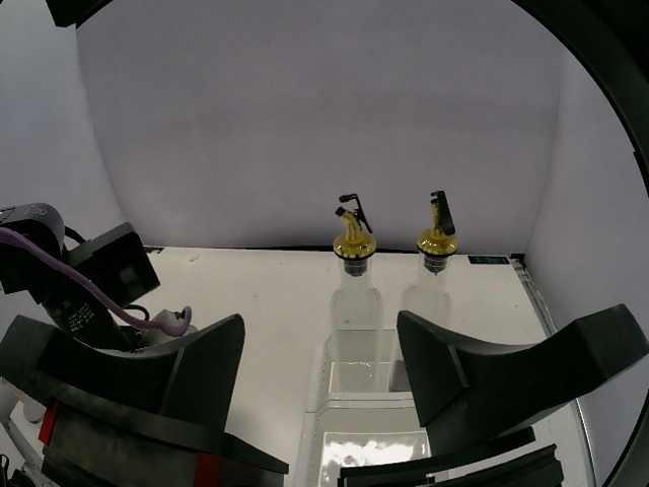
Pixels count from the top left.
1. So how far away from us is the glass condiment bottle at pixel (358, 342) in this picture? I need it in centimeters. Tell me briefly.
The glass condiment bottle at pixel (358, 342) sits 26.8 cm from the camera.
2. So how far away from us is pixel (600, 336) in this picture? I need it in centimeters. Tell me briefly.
Pixel (600, 336) sits 2.8 cm from the camera.
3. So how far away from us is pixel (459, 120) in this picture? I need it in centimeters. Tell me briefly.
Pixel (459, 120) sits 47.4 cm from the camera.
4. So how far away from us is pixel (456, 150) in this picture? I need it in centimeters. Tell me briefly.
Pixel (456, 150) sits 51.2 cm from the camera.
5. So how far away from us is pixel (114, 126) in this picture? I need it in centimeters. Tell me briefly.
Pixel (114, 126) sits 58.9 cm from the camera.
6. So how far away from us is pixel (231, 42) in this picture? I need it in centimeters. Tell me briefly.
Pixel (231, 42) sits 44.9 cm from the camera.
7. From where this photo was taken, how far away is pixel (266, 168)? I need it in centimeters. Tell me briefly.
The camera sees pixel (266, 168) at a depth of 62.1 cm.
